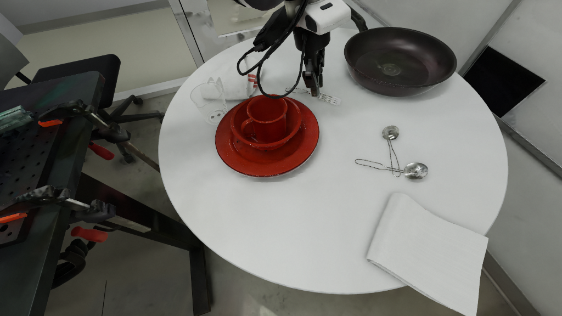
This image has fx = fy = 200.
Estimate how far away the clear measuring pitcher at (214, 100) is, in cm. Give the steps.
True span ≈ 9.9 cm
Edges: (202, 83), (224, 115)
Apparent span = √((224 - 202)² + (115 - 83)²) = 39 px
Distance = focal length × true span / apparent span = 200 × 9.9 / 39 = 50.8 cm
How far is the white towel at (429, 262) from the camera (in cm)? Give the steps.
True span ≈ 14.2 cm
Edges: (415, 289), (451, 222)
Apparent span = √((451 - 415)² + (289 - 222)²) = 76 px
Distance = focal length × true span / apparent span = 200 × 14.2 / 76 = 37.4 cm
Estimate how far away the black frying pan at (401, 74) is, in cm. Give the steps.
True span ≈ 30.6 cm
Edges: (346, 42), (445, 80)
Apparent span = √((445 - 346)² + (80 - 42)²) = 106 px
Distance = focal length × true span / apparent span = 200 × 30.6 / 106 = 57.7 cm
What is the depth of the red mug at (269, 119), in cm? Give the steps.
True span ≈ 9.0 cm
Edges: (248, 115), (285, 122)
Apparent span = √((285 - 248)² + (122 - 115)²) = 38 px
Distance = focal length × true span / apparent span = 200 × 9.0 / 38 = 47.4 cm
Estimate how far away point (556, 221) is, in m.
0.68
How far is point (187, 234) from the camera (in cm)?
91.9
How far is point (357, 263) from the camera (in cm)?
37.0
